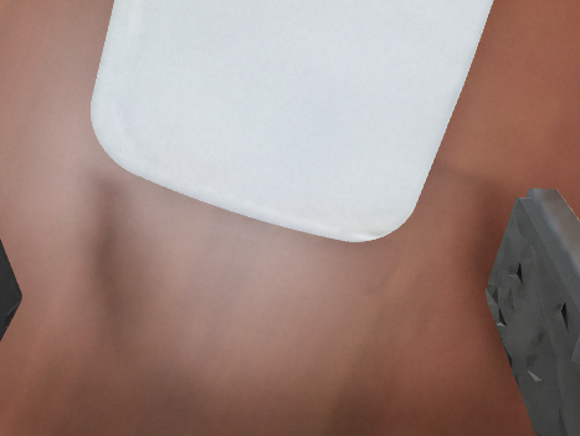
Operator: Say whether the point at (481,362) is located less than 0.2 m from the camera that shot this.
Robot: Yes.
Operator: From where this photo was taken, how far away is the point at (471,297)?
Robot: 0.127 m.
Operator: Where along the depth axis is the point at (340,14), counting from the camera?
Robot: 0.082 m.
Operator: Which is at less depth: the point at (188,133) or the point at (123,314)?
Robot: The point at (188,133).
